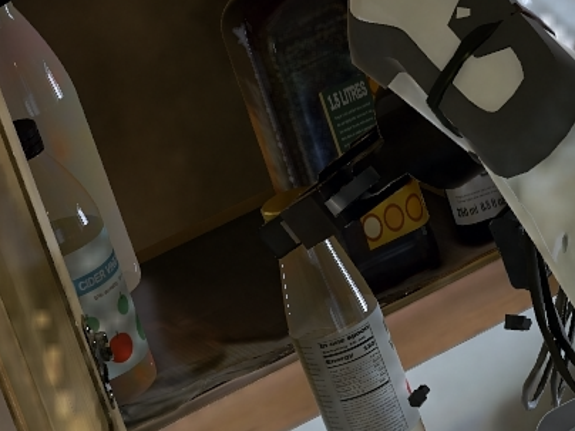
Which sits in front relative to the camera, the small clear vinegar bottle at (332, 334) or the spot at pixel (158, 6)? Answer in a sentence.
Of the small clear vinegar bottle at (332, 334) and the spot at pixel (158, 6), the lower depth value goes to the small clear vinegar bottle at (332, 334).

Which has the larger depth value, the spot at pixel (165, 290) or the spot at pixel (441, 142)? Answer in a sentence.
Of the two, the spot at pixel (165, 290) and the spot at pixel (441, 142), the farther is the spot at pixel (165, 290).

From the viewpoint of this shot, is the spot at pixel (133, 14) under 5 m away? Reply YES or NO.
YES

Tell me how far it is between the spot at pixel (158, 6) and the small clear vinegar bottle at (332, 334). Measure in meters. Answer in a sentence.
The real-world distance between the spot at pixel (158, 6) and the small clear vinegar bottle at (332, 334) is approximately 0.45 m.

What's the camera's distance to the spot at pixel (554, 282) (meters)? Answer in a sentence.
Relative to the camera, the spot at pixel (554, 282) sits at a depth of 2.17 m.

I need the actual distance from the spot at pixel (133, 14) to the spot at pixel (554, 282), not the on-screen one. Measure in meters. Answer in a sentence.
As the crow flies, the spot at pixel (133, 14) to the spot at pixel (554, 282) is 0.36 m.

Please determine how far apart the spot at pixel (441, 142) and the spot at pixel (501, 397) are. Measure in meters. Answer in a sentence.
Measured in 3D, the distance from the spot at pixel (441, 142) to the spot at pixel (501, 397) is 0.74 m.

Give me the direct distance from the spot at pixel (190, 105) to the spot at pixel (165, 290). Measure in meters. Answer in a sentence.
The spot at pixel (190, 105) and the spot at pixel (165, 290) are 0.15 m apart.

